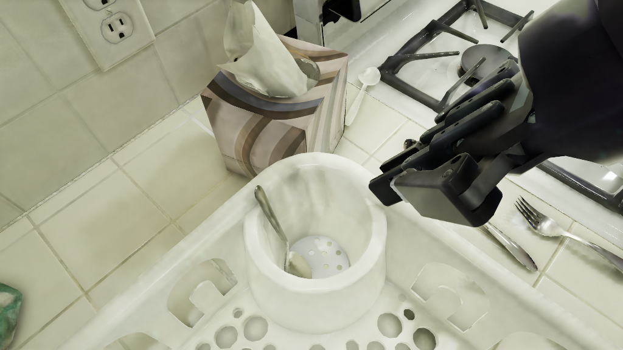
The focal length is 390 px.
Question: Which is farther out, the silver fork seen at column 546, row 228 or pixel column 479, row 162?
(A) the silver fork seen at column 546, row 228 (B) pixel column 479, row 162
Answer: A

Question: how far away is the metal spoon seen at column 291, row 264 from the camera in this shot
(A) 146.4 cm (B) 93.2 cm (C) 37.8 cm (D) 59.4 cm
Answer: C

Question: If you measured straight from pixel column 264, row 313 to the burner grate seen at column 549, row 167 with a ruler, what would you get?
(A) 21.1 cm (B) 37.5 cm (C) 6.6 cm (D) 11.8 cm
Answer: B

